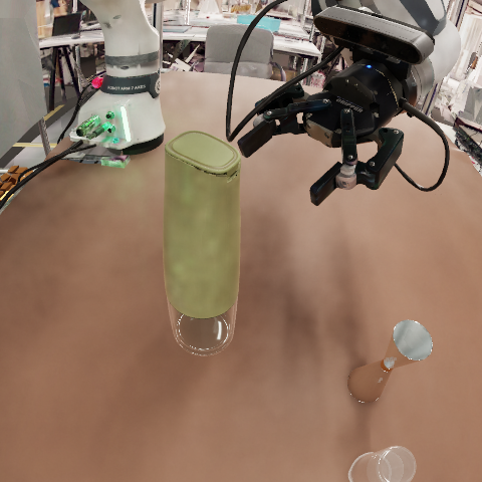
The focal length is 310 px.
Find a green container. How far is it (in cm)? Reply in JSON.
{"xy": [215, 238], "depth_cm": 22.2}
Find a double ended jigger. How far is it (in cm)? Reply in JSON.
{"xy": [405, 334], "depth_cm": 28.1}
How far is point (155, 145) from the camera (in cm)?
64.2
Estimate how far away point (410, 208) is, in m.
0.62
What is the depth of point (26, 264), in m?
0.38
